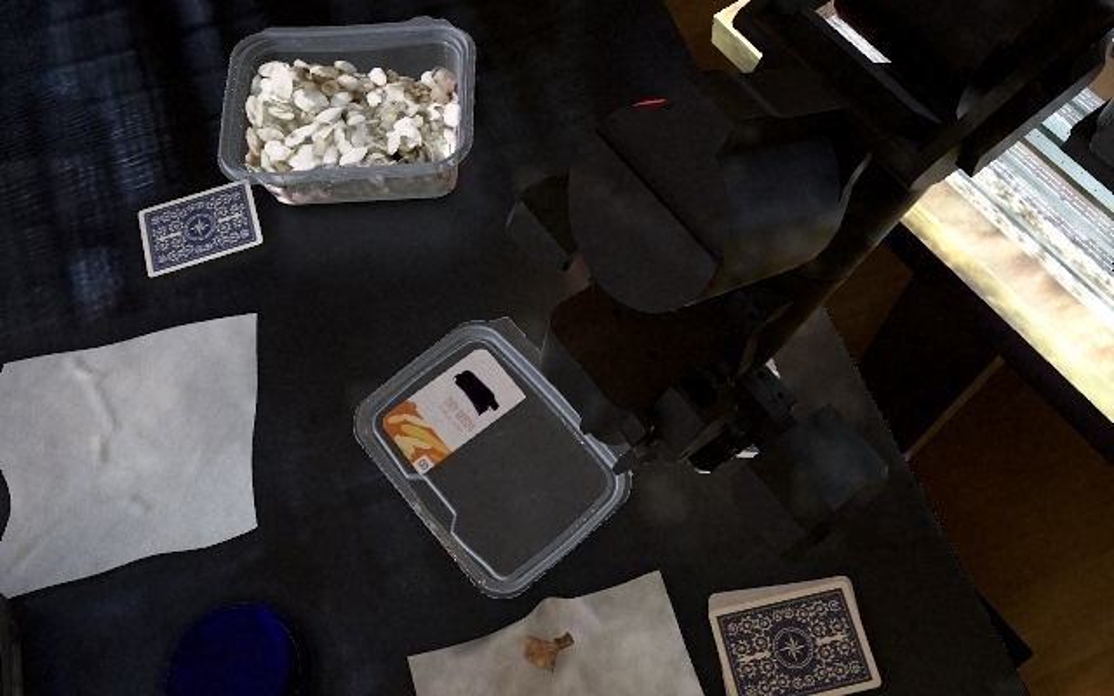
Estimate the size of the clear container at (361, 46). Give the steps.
Actual size ≈ 18.4 cm
Edges: (223, 117), (473, 104)
Apparent size = √((473 - 223)² + (117 - 104)²) = 250 px
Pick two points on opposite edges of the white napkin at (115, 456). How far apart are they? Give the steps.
Actual size ≈ 16.9 cm
Edges: (7, 480), (253, 427)
Apparent size = √((253 - 7)² + (480 - 427)²) = 252 px
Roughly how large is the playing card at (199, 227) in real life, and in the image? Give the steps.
Actual size ≈ 8.8 cm
Edges: (142, 244), (255, 211)
Apparent size = √((255 - 142)² + (244 - 211)²) = 118 px
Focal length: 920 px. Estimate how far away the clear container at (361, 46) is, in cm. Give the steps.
Depth = focal length × actual size / apparent size = 920 × 18.4 / 250 = 67.7 cm
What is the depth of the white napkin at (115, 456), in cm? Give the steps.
Depth = focal length × actual size / apparent size = 920 × 16.9 / 252 = 61.7 cm
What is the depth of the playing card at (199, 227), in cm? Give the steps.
Depth = focal length × actual size / apparent size = 920 × 8.8 / 118 = 68.6 cm
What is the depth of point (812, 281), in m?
0.319
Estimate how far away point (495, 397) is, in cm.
62.9
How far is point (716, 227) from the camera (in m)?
0.236
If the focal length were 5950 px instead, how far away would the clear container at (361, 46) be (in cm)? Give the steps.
Depth = focal length × actual size / apparent size = 5950 × 18.4 / 250 = 437.9 cm
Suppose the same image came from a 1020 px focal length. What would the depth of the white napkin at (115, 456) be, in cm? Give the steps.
Depth = focal length × actual size / apparent size = 1020 × 16.9 / 252 = 68.4 cm
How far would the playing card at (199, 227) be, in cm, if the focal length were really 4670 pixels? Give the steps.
Depth = focal length × actual size / apparent size = 4670 × 8.8 / 118 = 348.3 cm
